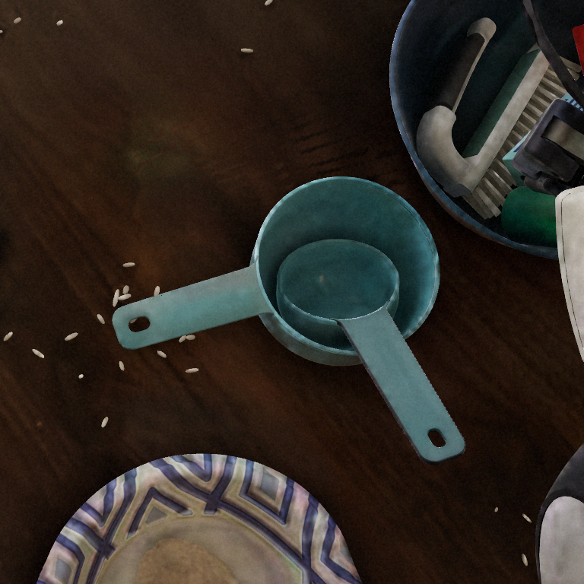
[request] between the point at (x=394, y=19) and the point at (x=68, y=498) which is further from camera
[reply] the point at (x=394, y=19)
[request] How far back from the lens is the point at (x=544, y=74)?
[reply] 76.2 centimeters
[request] Can you measure the small measuring cup at (x=327, y=302) to the point at (x=279, y=77)?
[reply] 12.9 centimeters
[request] depth from camera for the small measuring cup at (x=327, y=302)
[reply] 71.8 centimeters
[request] Tell me how far into the scene the point at (x=117, y=363) sits, measured from the camera.
[reply] 69.2 centimeters
[request] How far is the point at (x=279, y=77) from where the picture was taken?
[reply] 75.6 centimeters
[request] The point at (x=544, y=74) and the point at (x=68, y=498): distance?
[reply] 33.8 centimeters
